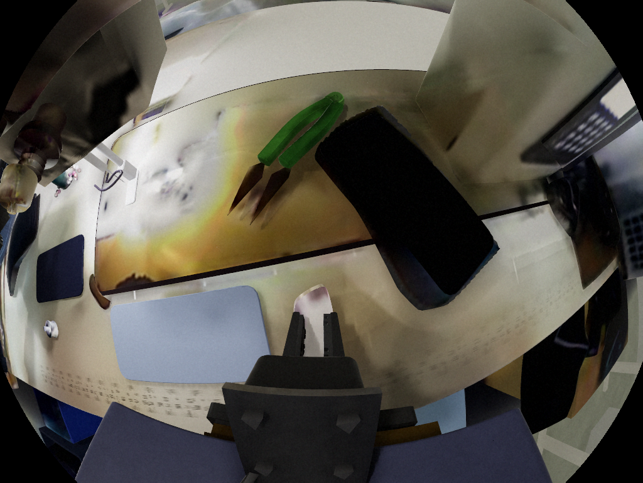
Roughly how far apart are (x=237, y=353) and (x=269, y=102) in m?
0.217

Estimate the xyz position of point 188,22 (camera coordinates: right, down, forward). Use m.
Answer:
(-0.382, -0.629, 0.390)

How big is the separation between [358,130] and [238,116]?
4.44 inches

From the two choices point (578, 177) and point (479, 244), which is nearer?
point (479, 244)

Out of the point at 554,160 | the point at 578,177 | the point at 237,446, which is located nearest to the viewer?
the point at 237,446

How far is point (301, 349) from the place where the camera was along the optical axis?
10.2 cm

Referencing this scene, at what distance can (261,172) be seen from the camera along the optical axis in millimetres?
170

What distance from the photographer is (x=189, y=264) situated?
6.27 inches

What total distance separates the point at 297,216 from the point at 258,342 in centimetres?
9.2

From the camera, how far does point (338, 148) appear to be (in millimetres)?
172

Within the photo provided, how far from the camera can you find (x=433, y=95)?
0.167 m

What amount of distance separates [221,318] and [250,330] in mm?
23

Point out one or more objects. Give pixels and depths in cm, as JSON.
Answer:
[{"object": "green snips", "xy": [326, 112], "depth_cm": 17.7}]

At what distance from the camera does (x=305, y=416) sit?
1.28 inches

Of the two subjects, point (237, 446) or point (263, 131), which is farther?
point (263, 131)

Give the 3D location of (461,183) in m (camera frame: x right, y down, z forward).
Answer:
(0.121, -0.050, 0.176)

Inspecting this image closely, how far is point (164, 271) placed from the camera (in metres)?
0.158

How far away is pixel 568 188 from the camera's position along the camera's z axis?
16.4 centimetres
